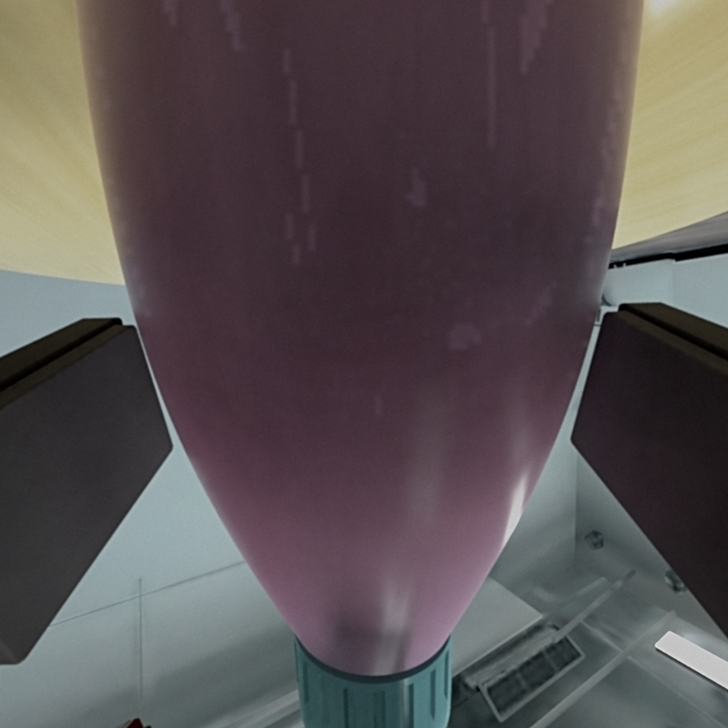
Question: Checking: how far is the surface at 457,325 from the surface at 329,631 (cm)? Reply in plain English.
Answer: Close to 4.4 centimetres.

Question: Give me the range from the camera to the surface at 473,506. (Unit: cm) Reply in plain English.
Answer: Its depth is about 4.0 centimetres.

Question: Is it the surface at 385,666 or the surface at 457,325 that's farther from the camera? Reply in plain English.
Answer: The surface at 385,666 is more distant.

Question: Which object lies further away from the lens, the surface at 146,377 or the surface at 416,244? Reply in plain English.
Answer: That's the surface at 146,377.

Question: Along the viewing direction, how far away is the surface at 336,576 (cm)? Reply in plain English.
Answer: Somewhere near 4.3 centimetres.

